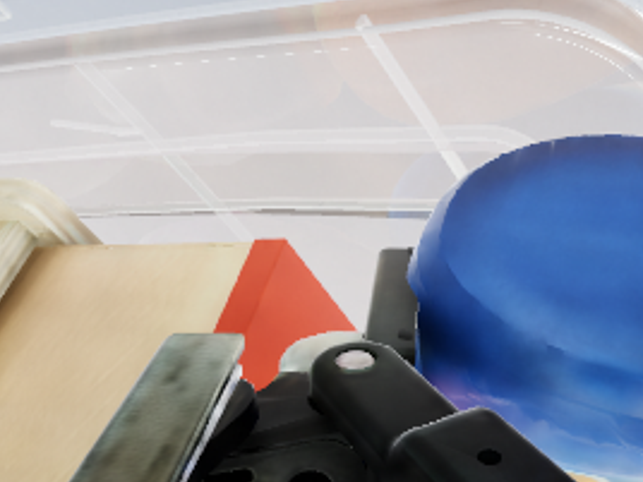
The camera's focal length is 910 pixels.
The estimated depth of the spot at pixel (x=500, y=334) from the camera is 0.124 m.
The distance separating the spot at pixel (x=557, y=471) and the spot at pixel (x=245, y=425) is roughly 0.040 m.
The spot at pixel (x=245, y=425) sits 0.111 m from the camera.
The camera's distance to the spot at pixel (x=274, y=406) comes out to 0.118 m.
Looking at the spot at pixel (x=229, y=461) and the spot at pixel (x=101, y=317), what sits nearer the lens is the spot at pixel (x=229, y=461).
